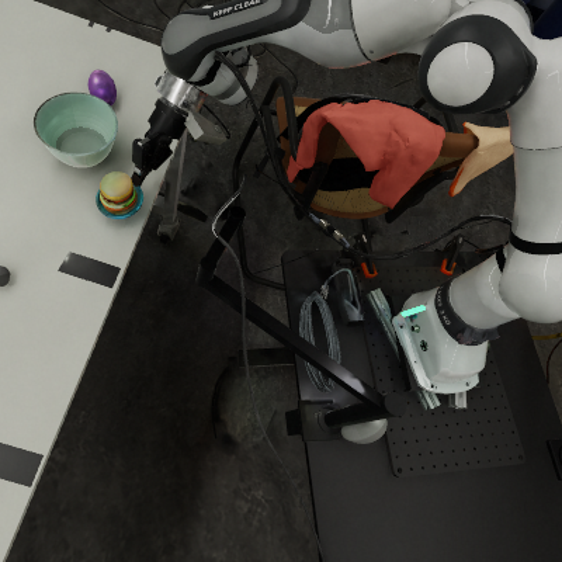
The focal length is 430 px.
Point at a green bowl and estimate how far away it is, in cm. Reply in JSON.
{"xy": [80, 128], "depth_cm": 96.2}
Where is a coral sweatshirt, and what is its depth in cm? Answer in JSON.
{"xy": [389, 139], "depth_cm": 93.3}
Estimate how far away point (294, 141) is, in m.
1.22
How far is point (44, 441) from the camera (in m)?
0.73
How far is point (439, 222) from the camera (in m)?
2.09
